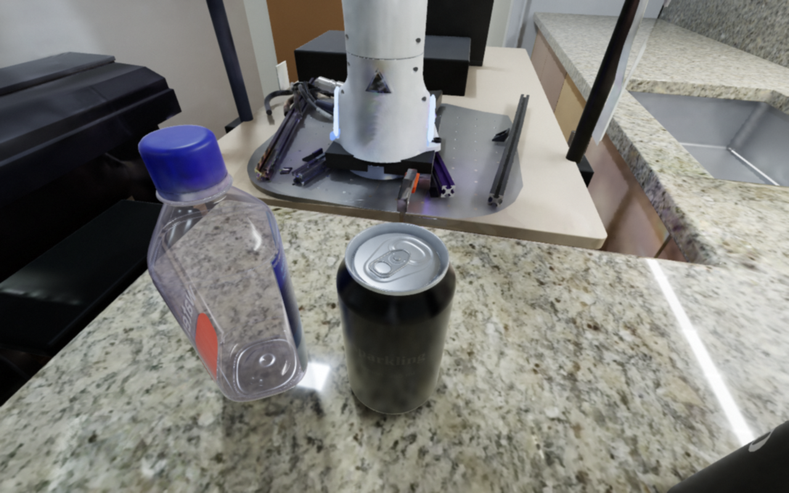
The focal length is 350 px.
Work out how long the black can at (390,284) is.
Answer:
approx. 0.123 m
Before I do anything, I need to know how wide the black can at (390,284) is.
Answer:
approx. 0.061 m
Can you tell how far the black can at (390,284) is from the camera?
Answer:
approx. 0.169 m
